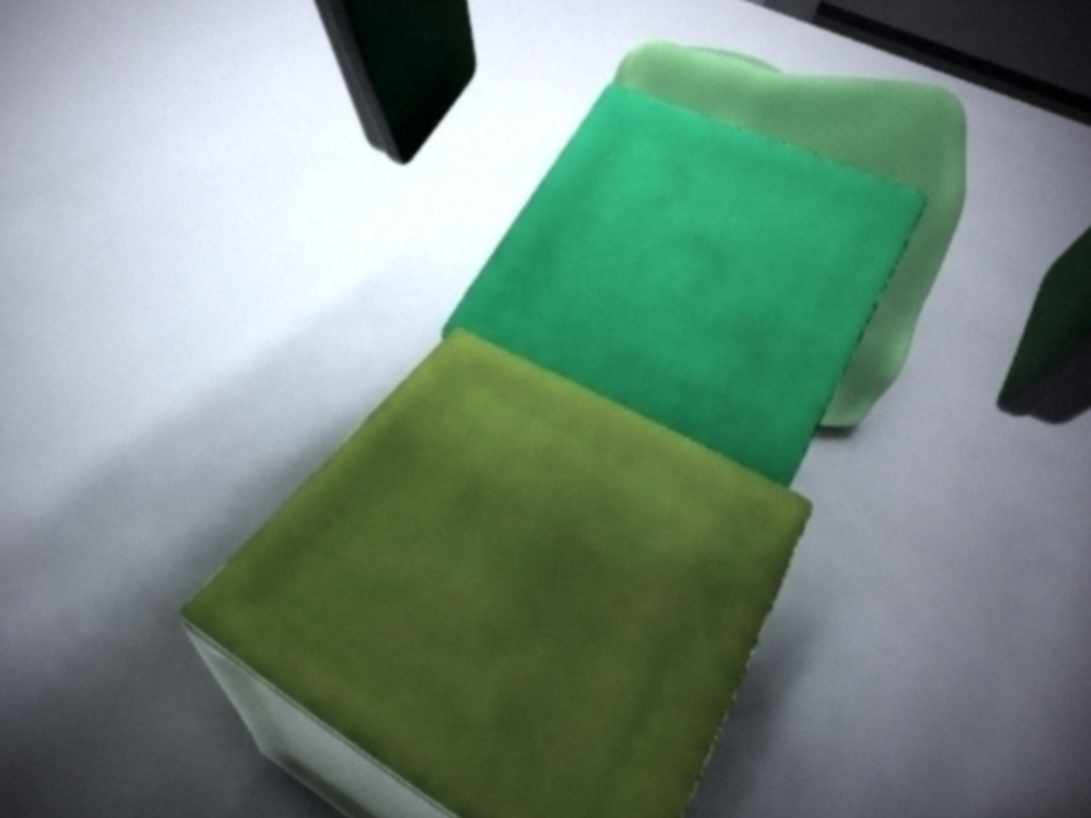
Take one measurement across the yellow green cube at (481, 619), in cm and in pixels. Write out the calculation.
Real span ≈ 5.4 cm
Endpoints: (270, 517), (719, 734)
Span in pixels = √((719 − 270)² + (734 − 517)²) = 499 px
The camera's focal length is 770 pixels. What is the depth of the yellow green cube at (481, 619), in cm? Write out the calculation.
Distance from the camera = focal length × real span / span in pixels = 770 × 5.4 / 499 = 8.3 cm
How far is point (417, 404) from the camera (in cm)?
10.1
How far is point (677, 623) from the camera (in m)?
0.08
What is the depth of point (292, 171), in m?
0.22
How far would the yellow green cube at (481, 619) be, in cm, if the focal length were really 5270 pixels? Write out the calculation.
Distance from the camera = focal length × real span / span in pixels = 5270 × 5.4 / 499 = 57.0 cm
